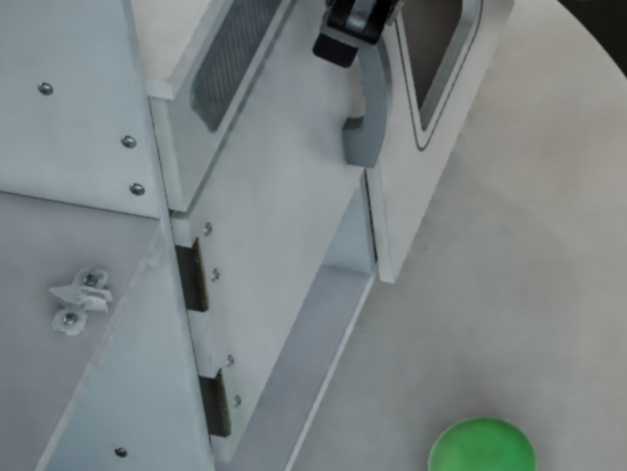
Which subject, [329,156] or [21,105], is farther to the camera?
[329,156]

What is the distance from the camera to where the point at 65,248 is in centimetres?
171.4

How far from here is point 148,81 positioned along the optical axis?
1.668 meters

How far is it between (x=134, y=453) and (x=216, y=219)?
0.159 m

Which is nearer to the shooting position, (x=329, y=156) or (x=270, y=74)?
(x=270, y=74)

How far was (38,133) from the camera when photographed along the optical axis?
67.16 inches

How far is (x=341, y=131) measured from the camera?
6.393 feet

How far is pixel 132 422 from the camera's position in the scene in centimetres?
184.5

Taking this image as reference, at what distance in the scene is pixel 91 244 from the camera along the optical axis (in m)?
1.714

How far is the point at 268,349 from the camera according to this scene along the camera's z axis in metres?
1.889

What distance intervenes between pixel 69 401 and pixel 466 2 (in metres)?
0.602

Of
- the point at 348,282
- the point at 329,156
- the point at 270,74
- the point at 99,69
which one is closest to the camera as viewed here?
the point at 99,69

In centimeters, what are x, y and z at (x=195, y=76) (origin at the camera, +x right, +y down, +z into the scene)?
(-5.7, -7.6, 170.6)

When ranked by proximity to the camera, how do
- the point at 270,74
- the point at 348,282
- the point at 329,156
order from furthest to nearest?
the point at 348,282 → the point at 329,156 → the point at 270,74

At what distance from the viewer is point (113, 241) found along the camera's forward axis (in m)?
1.714

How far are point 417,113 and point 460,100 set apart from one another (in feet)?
0.306

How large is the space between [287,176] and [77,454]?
184mm

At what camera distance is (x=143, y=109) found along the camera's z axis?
1.672m

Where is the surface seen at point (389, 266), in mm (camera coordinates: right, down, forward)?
(45, 18, 2082)

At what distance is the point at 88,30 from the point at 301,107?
25.3 centimetres

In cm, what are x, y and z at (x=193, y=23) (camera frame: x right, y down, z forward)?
(-5.7, -10.1, 169.1)

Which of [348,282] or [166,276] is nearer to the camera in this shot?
[166,276]

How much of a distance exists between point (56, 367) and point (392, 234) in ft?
1.471
